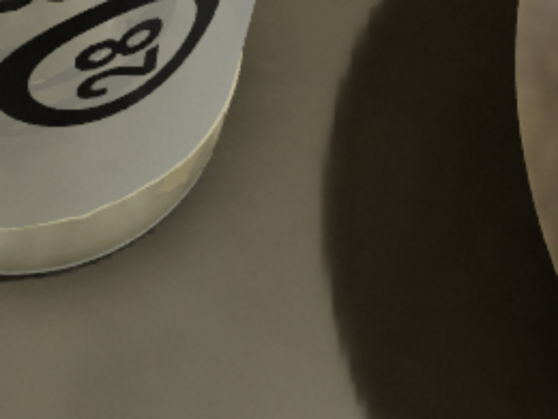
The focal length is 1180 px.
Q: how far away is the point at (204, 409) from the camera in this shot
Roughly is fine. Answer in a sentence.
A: The z-distance from the camera to the point at (204, 409) is 18 cm.
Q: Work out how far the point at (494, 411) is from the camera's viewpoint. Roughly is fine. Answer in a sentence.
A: In this image, the depth of the point at (494, 411) is roughly 18 cm.
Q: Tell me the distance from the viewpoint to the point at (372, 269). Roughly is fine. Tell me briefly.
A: The depth at the point at (372, 269) is 19 cm.
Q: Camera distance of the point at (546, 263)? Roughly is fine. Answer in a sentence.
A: The range from the camera to the point at (546, 263) is 19 cm.
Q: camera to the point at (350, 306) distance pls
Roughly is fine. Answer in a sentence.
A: The range from the camera to the point at (350, 306) is 19 cm.
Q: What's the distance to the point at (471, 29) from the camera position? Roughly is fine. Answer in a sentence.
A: From the viewpoint of this photo, the point at (471, 29) is 21 cm away.
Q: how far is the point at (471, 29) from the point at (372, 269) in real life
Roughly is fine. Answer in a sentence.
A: Going straight from the point at (372, 269) to the point at (471, 29) covers 5 cm.
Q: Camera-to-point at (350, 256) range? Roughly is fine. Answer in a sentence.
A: The image puts the point at (350, 256) at a depth of 19 cm.
